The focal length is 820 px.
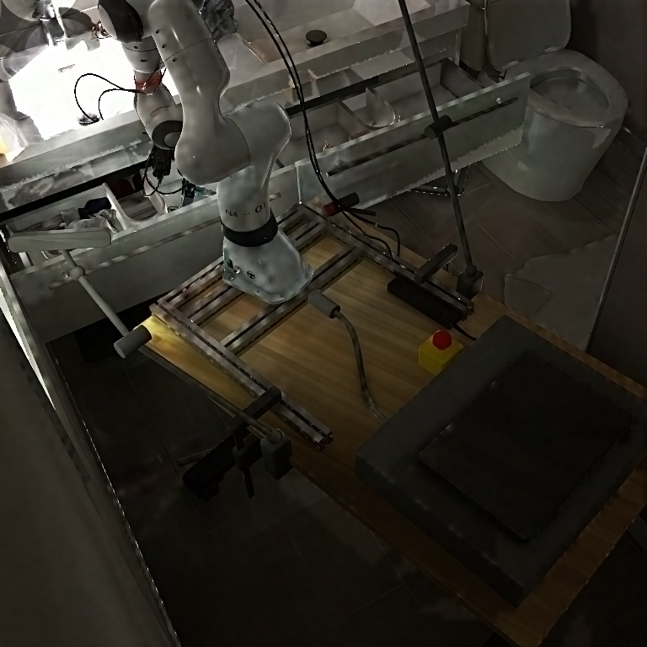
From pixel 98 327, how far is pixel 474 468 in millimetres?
1718

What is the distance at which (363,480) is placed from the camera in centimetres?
154.9

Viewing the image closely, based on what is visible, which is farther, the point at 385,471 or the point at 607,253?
the point at 607,253

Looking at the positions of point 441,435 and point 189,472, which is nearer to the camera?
point 441,435

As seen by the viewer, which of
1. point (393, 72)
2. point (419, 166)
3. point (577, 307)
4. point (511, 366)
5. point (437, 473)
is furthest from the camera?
point (393, 72)

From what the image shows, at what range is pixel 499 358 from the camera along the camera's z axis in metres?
1.626

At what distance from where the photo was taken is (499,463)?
4.743ft

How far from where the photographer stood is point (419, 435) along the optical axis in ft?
4.977

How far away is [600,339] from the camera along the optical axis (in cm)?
201.0

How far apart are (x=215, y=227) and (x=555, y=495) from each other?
1.088m

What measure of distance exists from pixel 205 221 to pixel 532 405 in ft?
3.104

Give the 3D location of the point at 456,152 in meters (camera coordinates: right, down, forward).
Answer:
(0.380, -0.491, 2.336)

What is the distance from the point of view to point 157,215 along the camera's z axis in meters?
2.148

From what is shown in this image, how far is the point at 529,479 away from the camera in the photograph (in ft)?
4.665

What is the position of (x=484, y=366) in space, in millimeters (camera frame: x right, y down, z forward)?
(320, 84, 1616)

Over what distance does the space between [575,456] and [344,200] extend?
87.6 cm

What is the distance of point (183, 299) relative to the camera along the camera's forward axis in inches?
72.74
